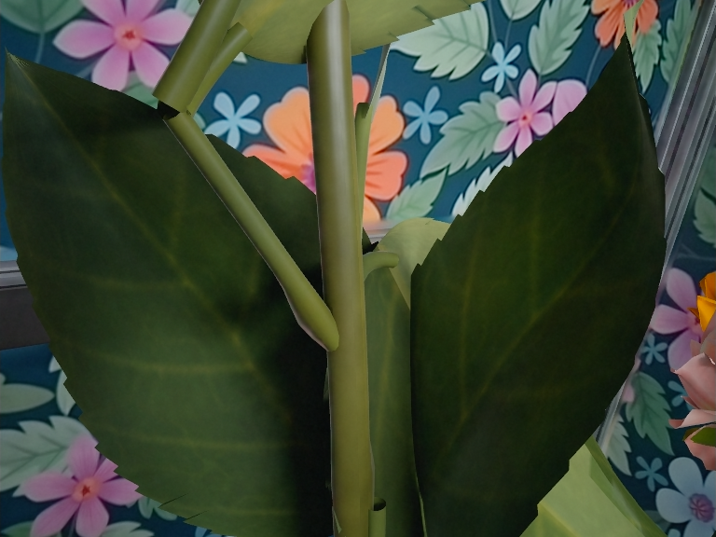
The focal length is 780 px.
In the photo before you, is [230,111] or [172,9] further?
[230,111]

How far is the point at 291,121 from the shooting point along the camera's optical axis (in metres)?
0.437

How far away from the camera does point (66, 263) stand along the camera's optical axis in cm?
8.4

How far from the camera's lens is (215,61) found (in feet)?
0.179

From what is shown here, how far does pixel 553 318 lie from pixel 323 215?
0.066 feet

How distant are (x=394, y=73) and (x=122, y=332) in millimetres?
401

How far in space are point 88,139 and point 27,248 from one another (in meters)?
0.013

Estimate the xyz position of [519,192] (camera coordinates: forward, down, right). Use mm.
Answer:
(70, -7, 14)

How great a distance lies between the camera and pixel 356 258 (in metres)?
0.063

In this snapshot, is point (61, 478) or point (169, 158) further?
point (61, 478)

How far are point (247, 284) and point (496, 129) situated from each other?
1.566 feet

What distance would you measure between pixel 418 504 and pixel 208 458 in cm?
2.5

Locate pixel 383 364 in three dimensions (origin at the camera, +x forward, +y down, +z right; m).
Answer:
(0.078, 0.010, 0.003)

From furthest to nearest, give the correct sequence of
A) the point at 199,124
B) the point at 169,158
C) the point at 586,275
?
the point at 199,124
the point at 169,158
the point at 586,275

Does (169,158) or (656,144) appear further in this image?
(656,144)

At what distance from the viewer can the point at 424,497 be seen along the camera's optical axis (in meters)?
0.077

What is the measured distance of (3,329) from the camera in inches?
13.65

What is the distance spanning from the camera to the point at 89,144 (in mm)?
83

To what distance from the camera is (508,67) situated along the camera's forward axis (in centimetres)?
52.1

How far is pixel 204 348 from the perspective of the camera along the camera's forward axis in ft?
0.284

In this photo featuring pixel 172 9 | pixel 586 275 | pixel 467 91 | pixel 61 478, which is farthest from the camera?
pixel 467 91

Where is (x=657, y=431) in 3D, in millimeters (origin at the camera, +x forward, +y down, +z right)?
(724, 151, 277)
